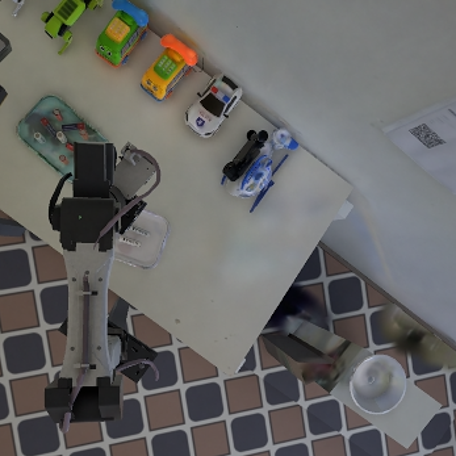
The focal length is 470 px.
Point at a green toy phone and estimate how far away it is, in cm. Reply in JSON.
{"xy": [120, 33], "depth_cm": 97.0}
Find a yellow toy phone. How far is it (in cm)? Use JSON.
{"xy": [182, 63], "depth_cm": 99.2}
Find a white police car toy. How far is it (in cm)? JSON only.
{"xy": [201, 122], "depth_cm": 102.3}
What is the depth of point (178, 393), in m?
1.82
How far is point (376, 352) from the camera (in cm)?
194.1
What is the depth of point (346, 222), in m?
1.42
